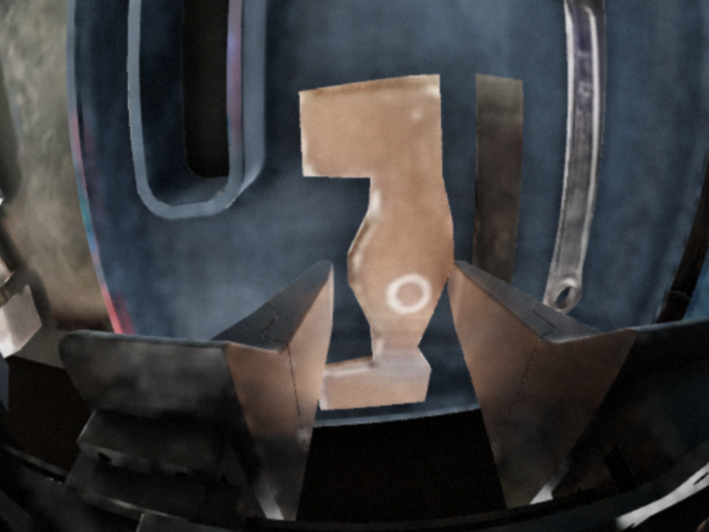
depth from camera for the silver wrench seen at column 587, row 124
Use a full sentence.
The distance from the camera to the silver wrench seen at column 587, row 124 comes out to 117 millimetres.
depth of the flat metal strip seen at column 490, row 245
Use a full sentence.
Relative to the camera, the flat metal strip seen at column 490, row 245 sits at a depth of 140 millimetres.
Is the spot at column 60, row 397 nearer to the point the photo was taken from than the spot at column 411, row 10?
Nope.
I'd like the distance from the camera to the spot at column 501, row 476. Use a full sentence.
The estimated depth of the spot at column 501, row 476 from the camera is 72 millimetres.
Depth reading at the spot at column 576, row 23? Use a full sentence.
Along the camera's viewing axis, the spot at column 576, row 23 is 100 millimetres out.
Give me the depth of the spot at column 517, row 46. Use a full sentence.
The distance from the camera to the spot at column 517, row 46 is 108 millimetres.
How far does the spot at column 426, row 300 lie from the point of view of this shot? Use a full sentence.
From the lens, the spot at column 426, row 300 is about 111 millimetres away.
